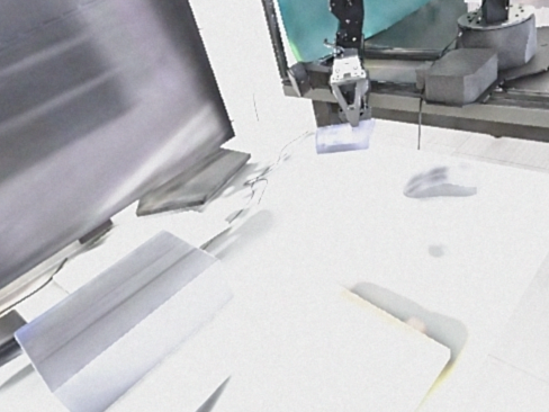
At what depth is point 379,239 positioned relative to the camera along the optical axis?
0.535 m

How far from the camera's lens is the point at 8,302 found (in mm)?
624

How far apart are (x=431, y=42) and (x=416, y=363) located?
867mm

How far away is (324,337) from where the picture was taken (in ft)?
1.370

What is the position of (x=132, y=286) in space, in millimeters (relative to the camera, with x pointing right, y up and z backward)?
(-156, -89, -479)

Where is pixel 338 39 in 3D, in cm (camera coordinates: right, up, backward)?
(12.4, 32.0, -84.6)

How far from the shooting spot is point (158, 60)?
689mm

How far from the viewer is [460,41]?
2.579 feet

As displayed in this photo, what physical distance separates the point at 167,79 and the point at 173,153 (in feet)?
0.398

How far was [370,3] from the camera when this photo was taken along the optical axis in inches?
44.87

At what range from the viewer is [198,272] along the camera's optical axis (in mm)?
470

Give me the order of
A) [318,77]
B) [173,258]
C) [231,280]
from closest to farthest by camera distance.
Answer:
1. [173,258]
2. [231,280]
3. [318,77]

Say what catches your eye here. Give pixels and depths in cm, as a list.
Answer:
- mouse (431, 186): 56.0 cm

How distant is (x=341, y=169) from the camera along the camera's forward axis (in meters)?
0.690

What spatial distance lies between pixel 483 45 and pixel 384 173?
0.317 meters

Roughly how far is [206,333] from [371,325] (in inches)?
7.25

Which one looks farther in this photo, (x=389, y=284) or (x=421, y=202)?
(x=421, y=202)

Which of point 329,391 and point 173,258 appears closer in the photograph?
point 329,391
